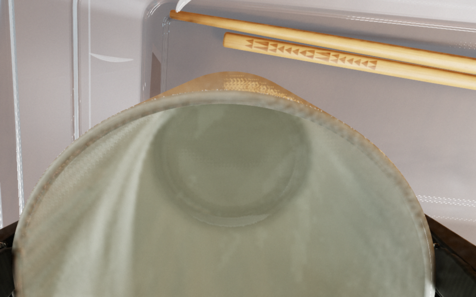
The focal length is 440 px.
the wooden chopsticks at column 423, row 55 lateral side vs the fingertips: Right.
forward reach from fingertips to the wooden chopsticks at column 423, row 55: 121 mm.
